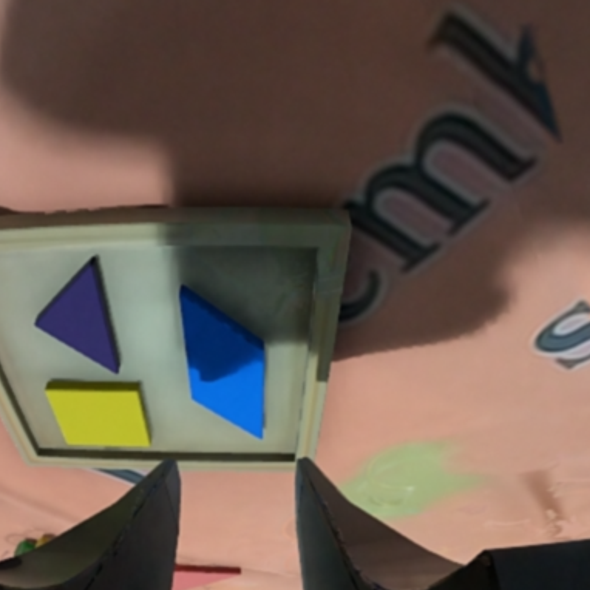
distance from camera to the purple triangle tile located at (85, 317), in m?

0.15 m

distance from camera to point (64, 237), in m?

0.13 m

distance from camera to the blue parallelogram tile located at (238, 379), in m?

0.17 m

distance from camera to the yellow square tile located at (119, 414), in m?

0.18 m

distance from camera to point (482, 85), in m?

0.12 m

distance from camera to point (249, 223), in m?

0.13 m

